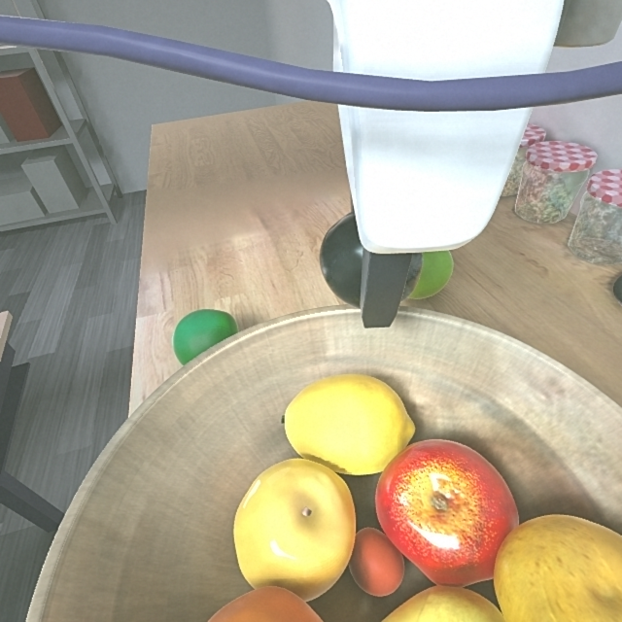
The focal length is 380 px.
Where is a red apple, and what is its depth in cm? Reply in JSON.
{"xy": [451, 500], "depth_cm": 20.7}
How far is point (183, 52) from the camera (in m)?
0.071
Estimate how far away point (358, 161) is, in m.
0.100
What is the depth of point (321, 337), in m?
0.296
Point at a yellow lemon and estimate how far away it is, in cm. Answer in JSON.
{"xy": [333, 438], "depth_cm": 23.8}
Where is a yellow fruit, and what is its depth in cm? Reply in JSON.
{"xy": [278, 527], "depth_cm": 20.1}
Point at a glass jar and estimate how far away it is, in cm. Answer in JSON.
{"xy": [544, 190], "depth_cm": 53.0}
